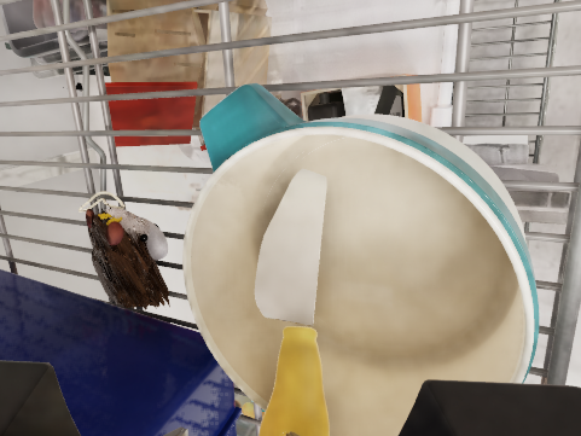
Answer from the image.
- I'd like to know the distance between the toy knife seen at (288, 285) and the brown shaggy toy seen at (132, 273). In cm, please. Return JSON.
- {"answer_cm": 9.6}
- In this image, which is closer: the brown shaggy toy seen at (132, 273) or the toy knife seen at (288, 285)? Return JSON.
- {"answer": "toy knife"}
- Tell me how far into the scene the spot at (364, 260) sits, measured from the camera. In cm, please. Return JSON.
- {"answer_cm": 21.1}
- Estimate the camera's range to the spot at (326, 353). In cm, please. Return JSON.
- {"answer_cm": 22.5}
- How far off is the spot at (500, 319) from whoever took this picture? In cm, please. Return JSON.
- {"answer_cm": 18.7}
- what is distance of the spot at (53, 153) to the camera
In cm, please. Return JSON.
- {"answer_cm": 117.3}
- In this photo, does the spot at (449, 294) lie less than 9 centimeters from the point the shot was taken from? Return JSON.
- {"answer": false}
- How much is the distance from the spot at (559, 240) to the spot at (500, 319)? In cm, please. Return JSON.
- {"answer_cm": 3.7}
